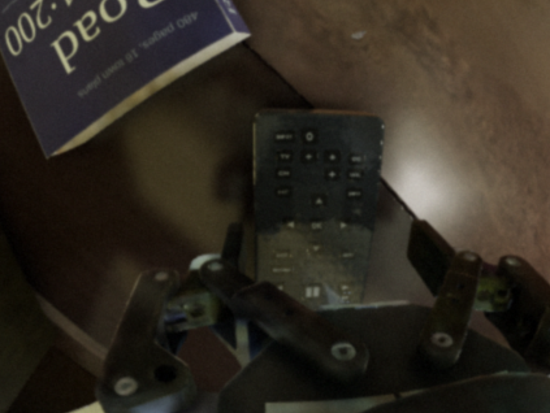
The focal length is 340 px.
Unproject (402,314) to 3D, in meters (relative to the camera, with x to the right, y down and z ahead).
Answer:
(0.038, 0.032, 0.093)

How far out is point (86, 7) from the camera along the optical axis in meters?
0.115

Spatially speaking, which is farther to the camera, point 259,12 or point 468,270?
point 259,12

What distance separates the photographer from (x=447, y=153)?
0.572ft

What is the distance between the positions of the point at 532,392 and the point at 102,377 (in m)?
0.085

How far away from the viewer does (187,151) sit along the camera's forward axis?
169 mm

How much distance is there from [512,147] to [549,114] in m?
0.045

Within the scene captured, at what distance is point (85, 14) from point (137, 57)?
0.035m

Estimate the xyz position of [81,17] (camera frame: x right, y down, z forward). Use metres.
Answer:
(-0.085, -0.082, 0.117)

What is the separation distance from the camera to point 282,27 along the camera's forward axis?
0.491ft

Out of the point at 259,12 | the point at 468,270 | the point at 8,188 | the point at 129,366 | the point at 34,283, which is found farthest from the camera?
the point at 34,283

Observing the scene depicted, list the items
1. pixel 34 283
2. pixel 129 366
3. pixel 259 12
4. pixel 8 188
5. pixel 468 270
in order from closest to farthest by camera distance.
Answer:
1. pixel 129 366
2. pixel 468 270
3. pixel 259 12
4. pixel 8 188
5. pixel 34 283

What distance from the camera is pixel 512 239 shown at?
195 millimetres

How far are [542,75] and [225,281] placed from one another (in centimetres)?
23.2

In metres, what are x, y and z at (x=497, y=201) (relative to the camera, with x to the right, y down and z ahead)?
(0.142, -0.002, 0.186)

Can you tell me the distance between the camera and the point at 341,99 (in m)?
0.161

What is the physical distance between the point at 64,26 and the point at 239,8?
8.4 cm

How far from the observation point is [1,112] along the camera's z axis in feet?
0.518

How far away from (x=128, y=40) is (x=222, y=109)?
0.190 ft

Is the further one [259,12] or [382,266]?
[382,266]

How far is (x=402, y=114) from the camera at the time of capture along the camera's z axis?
166 millimetres

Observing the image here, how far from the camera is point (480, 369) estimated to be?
0.069 metres

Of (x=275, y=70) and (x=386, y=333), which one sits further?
(x=275, y=70)
